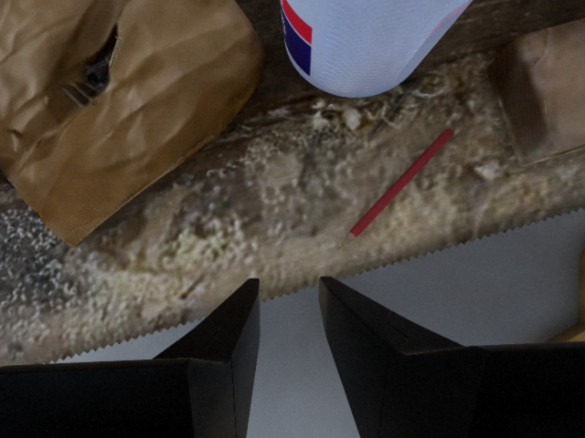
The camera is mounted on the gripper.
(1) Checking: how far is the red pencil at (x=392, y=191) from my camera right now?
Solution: Approximately 18.1 cm.
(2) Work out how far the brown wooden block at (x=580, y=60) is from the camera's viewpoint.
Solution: 16.8 cm.
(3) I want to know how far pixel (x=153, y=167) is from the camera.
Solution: Approximately 16.9 cm.
